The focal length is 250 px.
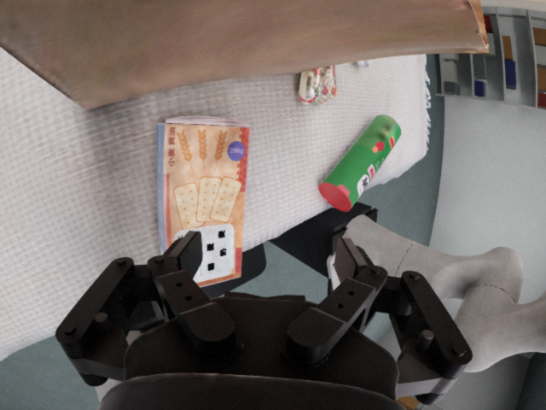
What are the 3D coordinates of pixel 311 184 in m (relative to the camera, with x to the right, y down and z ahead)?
(0.065, -0.033, 0.405)

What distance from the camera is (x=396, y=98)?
0.51 m

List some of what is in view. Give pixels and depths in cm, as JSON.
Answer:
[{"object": "green chips can", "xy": [343, 173], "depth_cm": 38.0}]

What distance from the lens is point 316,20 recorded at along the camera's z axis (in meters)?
0.09

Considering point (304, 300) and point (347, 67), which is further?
point (347, 67)

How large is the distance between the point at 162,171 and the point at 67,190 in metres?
0.11

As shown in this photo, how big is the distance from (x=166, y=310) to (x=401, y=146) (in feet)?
2.14

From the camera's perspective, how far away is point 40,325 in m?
0.19

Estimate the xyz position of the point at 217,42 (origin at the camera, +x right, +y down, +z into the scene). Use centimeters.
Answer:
(-3.0, -8.8, 11.1)

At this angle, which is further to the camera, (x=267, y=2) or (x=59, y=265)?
(x=59, y=265)

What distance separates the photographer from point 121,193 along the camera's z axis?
0.766ft

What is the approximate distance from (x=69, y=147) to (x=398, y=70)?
2.184 ft

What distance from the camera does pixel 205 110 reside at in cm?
26.6

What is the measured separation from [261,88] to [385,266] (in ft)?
1.23

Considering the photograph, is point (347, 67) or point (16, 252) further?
point (347, 67)

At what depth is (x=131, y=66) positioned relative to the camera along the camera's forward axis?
10.6 centimetres

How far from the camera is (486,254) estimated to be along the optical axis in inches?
12.97

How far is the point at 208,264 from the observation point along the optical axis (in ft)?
0.91
